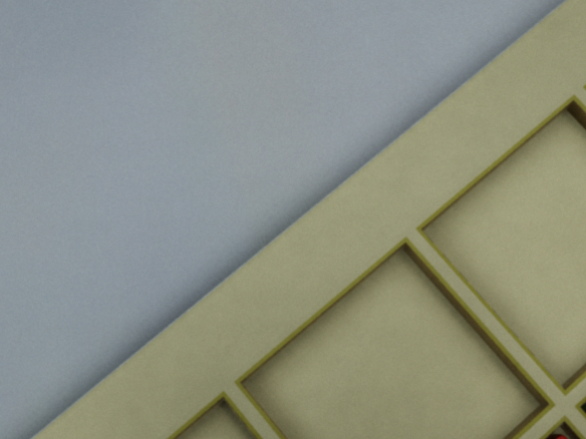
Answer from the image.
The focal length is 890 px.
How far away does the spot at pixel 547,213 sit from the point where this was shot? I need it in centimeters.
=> Maybe 11.5 cm.
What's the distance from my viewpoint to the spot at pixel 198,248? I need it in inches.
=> The depth is 4.7 in.
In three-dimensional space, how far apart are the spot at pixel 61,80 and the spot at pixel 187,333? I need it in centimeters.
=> Roughly 4.1 cm.
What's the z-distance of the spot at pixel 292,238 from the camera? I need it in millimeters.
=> I'd say 111 mm.
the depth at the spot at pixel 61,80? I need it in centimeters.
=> Looks like 12.4 cm.
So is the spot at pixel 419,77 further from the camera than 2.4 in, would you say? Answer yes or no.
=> Yes.
